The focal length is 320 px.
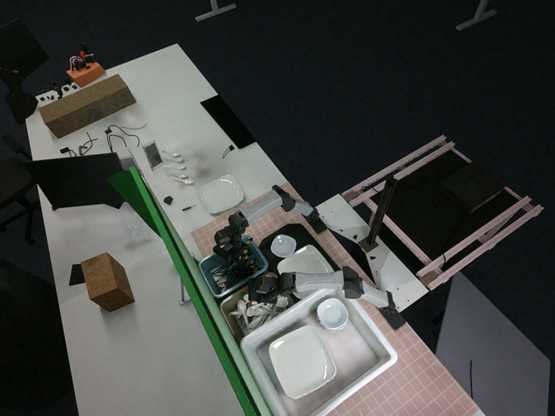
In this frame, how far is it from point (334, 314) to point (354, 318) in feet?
0.303

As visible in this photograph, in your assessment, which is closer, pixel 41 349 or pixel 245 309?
pixel 245 309

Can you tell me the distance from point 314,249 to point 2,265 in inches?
71.13

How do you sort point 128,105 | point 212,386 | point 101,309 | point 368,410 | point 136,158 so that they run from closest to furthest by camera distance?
point 368,410
point 212,386
point 101,309
point 136,158
point 128,105

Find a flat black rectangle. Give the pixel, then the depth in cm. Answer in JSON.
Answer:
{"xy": [221, 111], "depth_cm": 236.3}

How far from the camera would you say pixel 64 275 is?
1.735m

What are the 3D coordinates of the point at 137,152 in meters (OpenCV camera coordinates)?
(-0.980, -0.389, 2.220)

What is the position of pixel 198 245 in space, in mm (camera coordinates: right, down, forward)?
(-443, 207, 1769)

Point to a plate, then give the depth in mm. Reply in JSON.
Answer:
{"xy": [225, 195], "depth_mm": 1926}

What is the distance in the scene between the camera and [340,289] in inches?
47.19

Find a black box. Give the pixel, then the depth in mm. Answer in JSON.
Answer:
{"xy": [471, 189], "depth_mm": 1790}

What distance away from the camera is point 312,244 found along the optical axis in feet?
5.606

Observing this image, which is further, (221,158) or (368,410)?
(221,158)

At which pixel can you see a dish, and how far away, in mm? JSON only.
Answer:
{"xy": [287, 249], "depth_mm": 1700}

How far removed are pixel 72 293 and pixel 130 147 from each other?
3.474 ft

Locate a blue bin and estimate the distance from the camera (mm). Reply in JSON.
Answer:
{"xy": [210, 261], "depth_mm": 1636}

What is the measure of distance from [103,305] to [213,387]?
25.96 inches

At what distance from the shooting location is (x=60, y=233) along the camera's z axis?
1.894 m

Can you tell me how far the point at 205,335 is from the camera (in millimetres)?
1498

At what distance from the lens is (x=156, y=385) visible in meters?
1.399

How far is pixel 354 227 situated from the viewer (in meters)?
1.754

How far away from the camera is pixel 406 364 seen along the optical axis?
1360 mm
